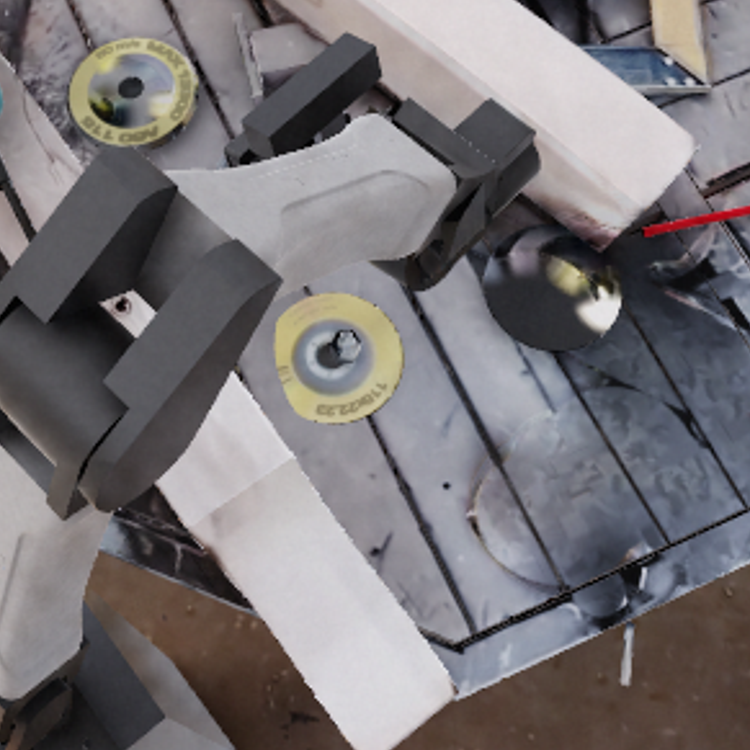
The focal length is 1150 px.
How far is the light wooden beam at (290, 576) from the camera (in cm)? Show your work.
Physical size ≈ 7.1 cm
Opposite edges: (250, 605), (347, 536)
Size in the image = sqrt((347 - 250)^2 + (605 - 536)^2) = 119 px
Depth = focal length * physical size / size in the image = 1150 * 7.1 / 119 = 68.6 cm
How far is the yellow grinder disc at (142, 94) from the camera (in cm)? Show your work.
Physical size ≈ 10.8 cm
Opposite edges: (67, 94), (197, 94)
Size in the image = 197 - 67 = 130 px
Depth = focal length * physical size / size in the image = 1150 * 10.8 / 130 = 95.5 cm
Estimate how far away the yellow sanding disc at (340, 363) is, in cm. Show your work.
Physical size ≈ 10.1 cm
Opposite edges: (340, 294), (340, 424)
Size in the image = 424 - 294 = 130 px
Depth = focal length * physical size / size in the image = 1150 * 10.1 / 130 = 89.3 cm
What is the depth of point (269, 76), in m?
0.93
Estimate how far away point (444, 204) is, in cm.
60.0
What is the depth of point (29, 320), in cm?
47.1
